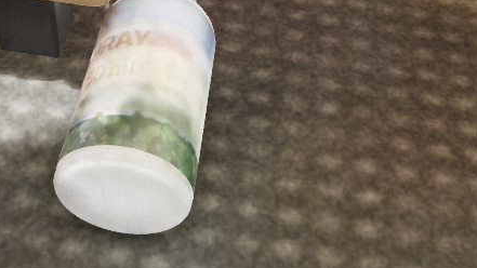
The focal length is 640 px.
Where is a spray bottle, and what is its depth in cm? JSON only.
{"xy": [137, 135], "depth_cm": 36.6}
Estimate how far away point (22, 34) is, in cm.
50.0
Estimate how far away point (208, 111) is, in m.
0.49
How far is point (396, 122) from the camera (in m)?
0.49
